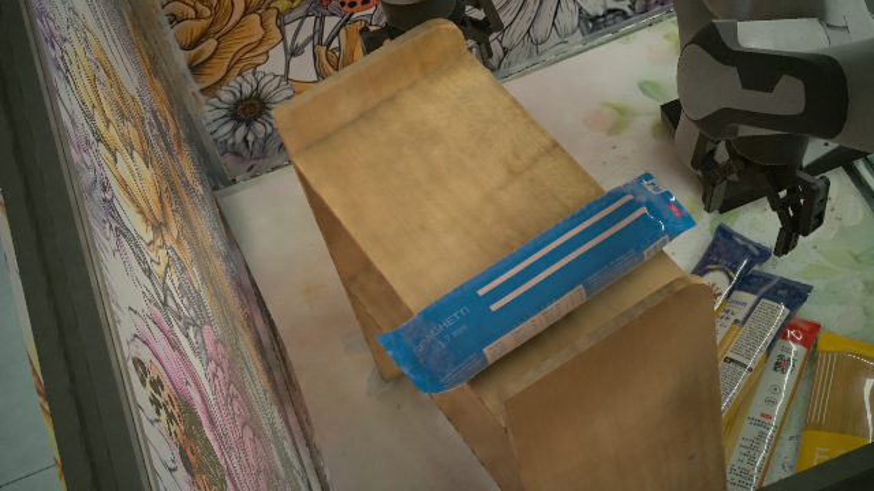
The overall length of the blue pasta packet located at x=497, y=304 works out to 1 ft.
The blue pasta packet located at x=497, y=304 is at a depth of 4 ft.
